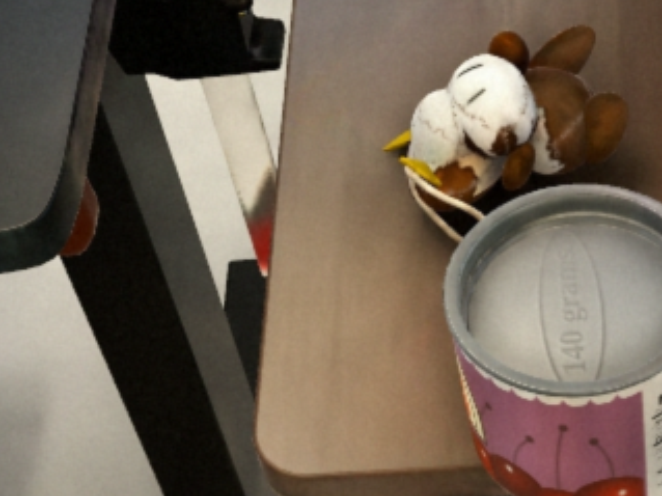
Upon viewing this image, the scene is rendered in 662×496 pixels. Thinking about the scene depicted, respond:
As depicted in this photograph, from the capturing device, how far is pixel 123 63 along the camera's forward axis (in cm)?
65.7

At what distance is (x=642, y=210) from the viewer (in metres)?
0.452

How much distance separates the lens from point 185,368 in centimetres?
97.4

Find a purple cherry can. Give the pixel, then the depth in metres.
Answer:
[550,445], 0.437 metres

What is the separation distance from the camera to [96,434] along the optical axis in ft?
4.607

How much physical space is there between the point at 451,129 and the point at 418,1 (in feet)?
0.313

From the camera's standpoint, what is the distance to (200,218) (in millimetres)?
1530

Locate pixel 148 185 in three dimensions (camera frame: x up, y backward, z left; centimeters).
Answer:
(3.0, -90.0, 8.9)

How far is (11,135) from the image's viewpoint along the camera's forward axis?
0.524 metres

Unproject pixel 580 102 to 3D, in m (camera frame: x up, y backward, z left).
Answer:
(0.042, -0.519, -0.071)

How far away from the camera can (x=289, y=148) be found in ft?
1.848

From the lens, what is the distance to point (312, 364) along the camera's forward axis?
50.8 centimetres

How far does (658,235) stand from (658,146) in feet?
0.302

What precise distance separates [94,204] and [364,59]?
0.187 m

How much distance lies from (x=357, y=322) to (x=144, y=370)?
477 mm
